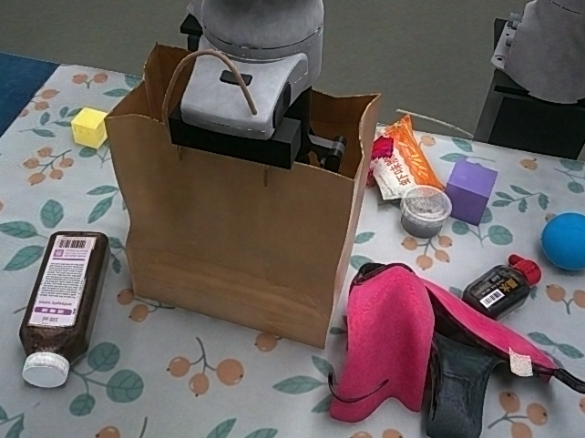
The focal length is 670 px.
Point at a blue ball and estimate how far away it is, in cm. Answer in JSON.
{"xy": [573, 230], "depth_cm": 72.8}
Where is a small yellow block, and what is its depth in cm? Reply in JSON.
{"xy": [86, 127], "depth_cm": 83.8}
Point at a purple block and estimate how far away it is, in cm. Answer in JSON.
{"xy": [480, 180], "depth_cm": 79.1}
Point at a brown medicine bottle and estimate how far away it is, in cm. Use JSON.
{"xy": [71, 256], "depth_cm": 68.2}
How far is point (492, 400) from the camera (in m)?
0.641
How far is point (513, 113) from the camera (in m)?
1.024
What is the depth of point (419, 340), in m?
0.592
